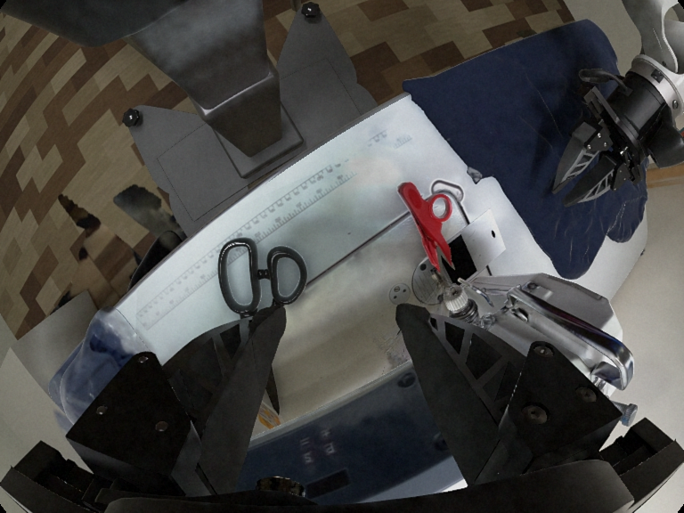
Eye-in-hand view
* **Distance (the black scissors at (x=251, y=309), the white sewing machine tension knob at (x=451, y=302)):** 193 mm
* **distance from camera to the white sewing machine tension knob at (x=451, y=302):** 186 mm
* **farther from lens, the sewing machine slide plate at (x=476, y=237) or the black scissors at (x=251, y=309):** The sewing machine slide plate
